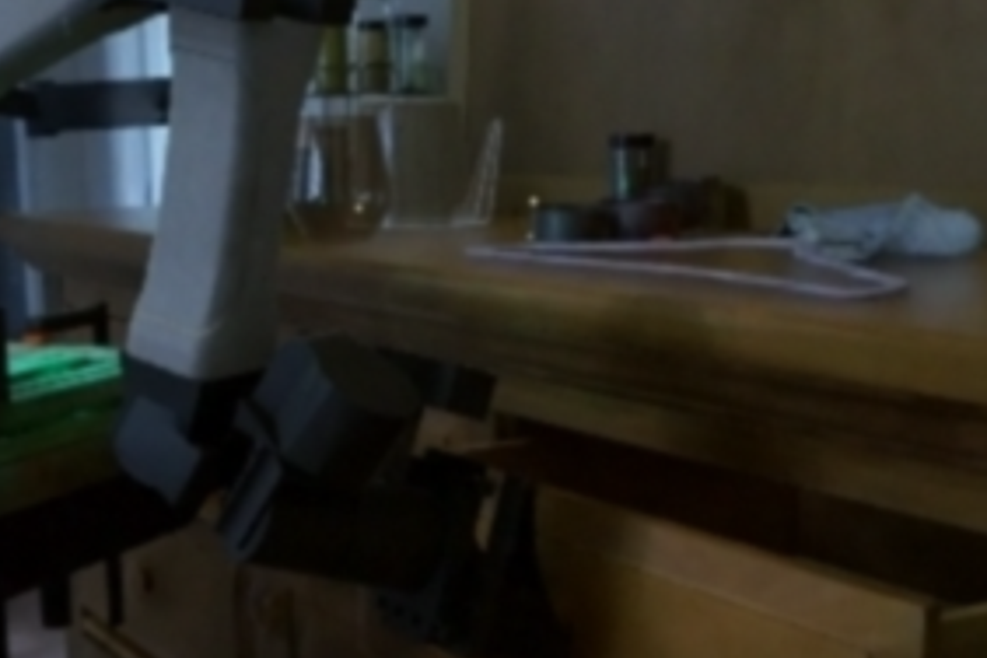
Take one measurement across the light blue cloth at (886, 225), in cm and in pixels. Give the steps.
True size ≈ 14.8 cm
Endpoints: (781, 229), (979, 222)
Size in the image = √((979 - 781)² + (229 - 222)²) = 198 px
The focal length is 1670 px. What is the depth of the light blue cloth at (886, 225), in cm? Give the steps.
Depth = focal length · true size / size in the image = 1670 · 14.8 / 198 = 124.8 cm
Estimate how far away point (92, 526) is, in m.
1.118
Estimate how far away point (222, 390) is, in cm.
85.9
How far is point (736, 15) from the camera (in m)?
1.477
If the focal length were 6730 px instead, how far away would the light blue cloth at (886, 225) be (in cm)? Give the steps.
Depth = focal length · true size / size in the image = 6730 · 14.8 / 198 = 503.1 cm
